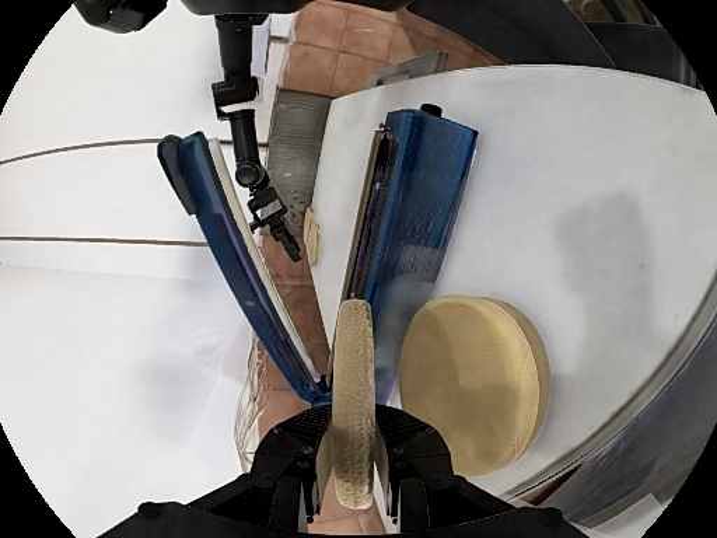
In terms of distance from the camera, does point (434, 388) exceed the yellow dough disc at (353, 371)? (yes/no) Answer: Yes.
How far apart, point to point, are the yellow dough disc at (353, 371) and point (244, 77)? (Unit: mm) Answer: About 756 mm.
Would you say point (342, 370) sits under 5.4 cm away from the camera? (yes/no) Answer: No.
